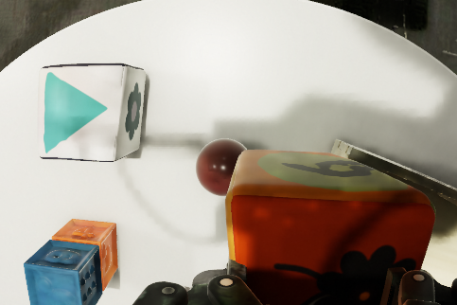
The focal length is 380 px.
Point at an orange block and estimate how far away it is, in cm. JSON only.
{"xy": [86, 234], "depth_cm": 35.2}
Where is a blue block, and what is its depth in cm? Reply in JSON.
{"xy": [60, 263], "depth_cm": 29.7}
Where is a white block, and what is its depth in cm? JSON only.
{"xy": [80, 117], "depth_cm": 27.7}
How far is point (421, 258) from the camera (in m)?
0.133
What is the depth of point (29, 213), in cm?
38.3
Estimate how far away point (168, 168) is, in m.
0.369
